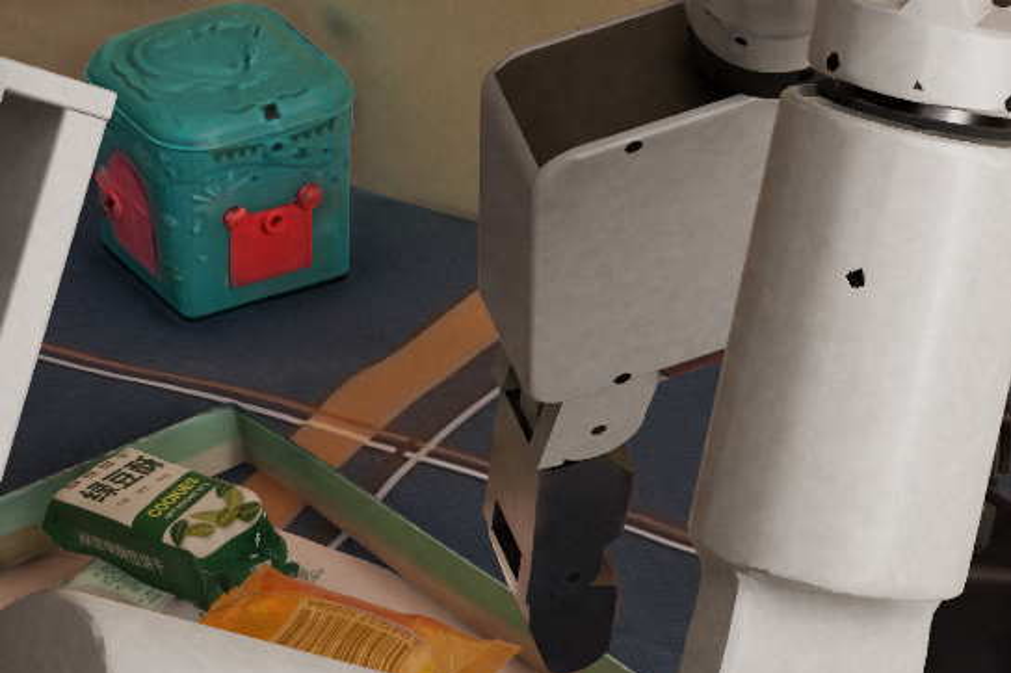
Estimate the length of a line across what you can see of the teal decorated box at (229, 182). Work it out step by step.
Actual span ≈ 11.1 cm
Edge pixels: (210, 6), (244, 308)
Apparent span = sqrt((244 - 210)^2 + (308 - 6)^2) = 304 px
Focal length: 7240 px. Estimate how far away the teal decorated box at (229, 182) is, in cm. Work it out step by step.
Distance from the camera = focal length * actual span / apparent span = 7240 * 11.1 / 304 = 264.4 cm
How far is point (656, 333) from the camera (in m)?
2.039
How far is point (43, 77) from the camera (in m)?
1.642
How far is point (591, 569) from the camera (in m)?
2.144
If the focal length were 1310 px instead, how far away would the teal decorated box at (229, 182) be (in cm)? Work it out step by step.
Distance from the camera = focal length * actual span / apparent span = 1310 * 11.1 / 304 = 47.8 cm
